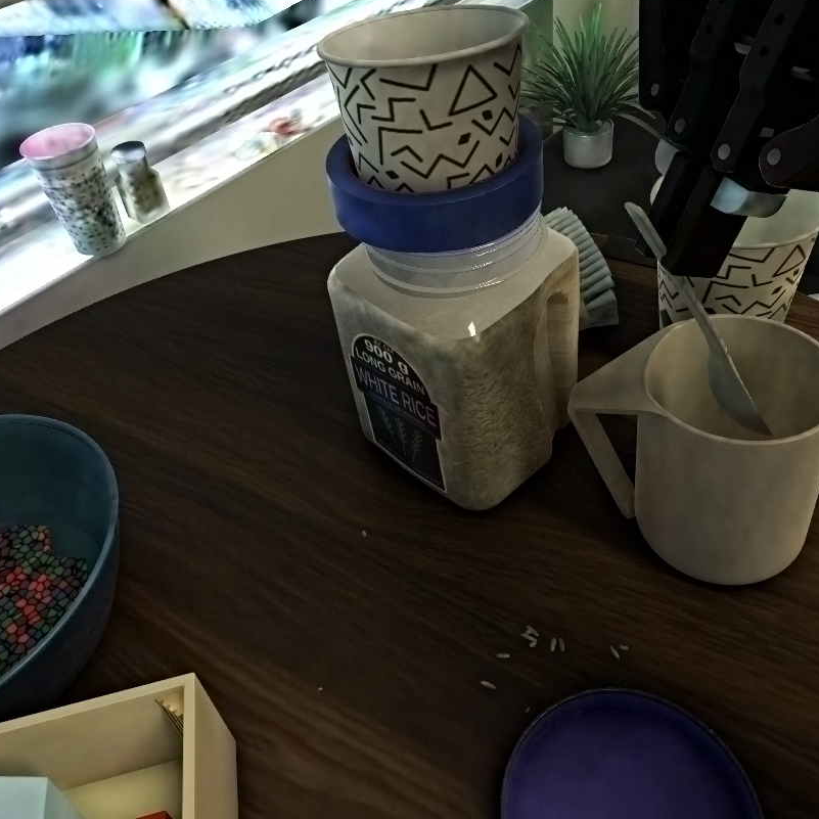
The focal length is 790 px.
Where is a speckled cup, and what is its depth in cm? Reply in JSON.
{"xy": [100, 228], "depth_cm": 101.5}
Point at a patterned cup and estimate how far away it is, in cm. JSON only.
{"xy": [413, 71], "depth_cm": 29.6}
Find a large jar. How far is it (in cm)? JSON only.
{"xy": [428, 357], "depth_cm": 35.2}
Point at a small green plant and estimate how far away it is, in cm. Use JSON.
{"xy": [595, 89], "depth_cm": 144.9}
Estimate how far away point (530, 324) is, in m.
0.363
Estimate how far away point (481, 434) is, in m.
0.375
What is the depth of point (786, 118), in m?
0.249
